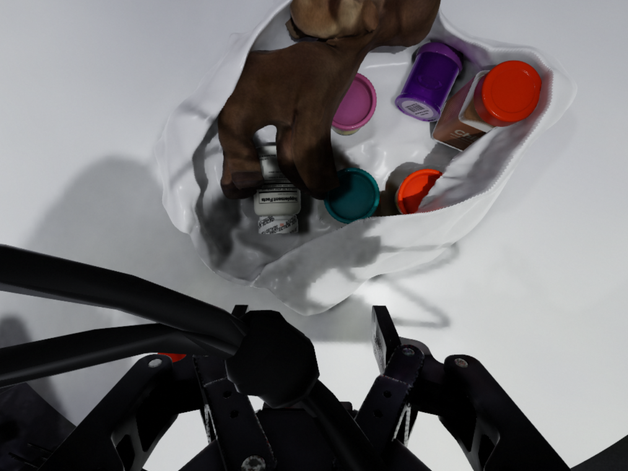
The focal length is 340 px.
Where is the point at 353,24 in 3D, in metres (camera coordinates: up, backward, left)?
(0.148, -0.235, -0.028)

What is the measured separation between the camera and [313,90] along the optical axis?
246mm

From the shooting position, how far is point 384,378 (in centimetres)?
11.5

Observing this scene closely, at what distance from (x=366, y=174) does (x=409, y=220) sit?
63 millimetres

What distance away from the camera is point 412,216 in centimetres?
25.7

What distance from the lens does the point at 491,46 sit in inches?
10.10

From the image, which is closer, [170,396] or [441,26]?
[170,396]

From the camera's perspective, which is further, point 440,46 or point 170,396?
point 440,46

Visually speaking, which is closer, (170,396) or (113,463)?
(113,463)

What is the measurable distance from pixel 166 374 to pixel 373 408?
0.251 feet

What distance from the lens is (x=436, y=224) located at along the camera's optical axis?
27.5 cm

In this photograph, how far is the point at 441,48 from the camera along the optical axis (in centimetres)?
30.0

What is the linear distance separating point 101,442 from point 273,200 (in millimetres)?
239

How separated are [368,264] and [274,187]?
11.2cm

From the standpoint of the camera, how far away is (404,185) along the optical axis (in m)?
0.30

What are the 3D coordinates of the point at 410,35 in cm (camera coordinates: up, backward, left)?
(15.9, -26.5, -7.7)

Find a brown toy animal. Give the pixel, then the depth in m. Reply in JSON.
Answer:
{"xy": [293, 93], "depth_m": 0.256}

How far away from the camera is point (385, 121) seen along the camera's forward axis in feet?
1.13
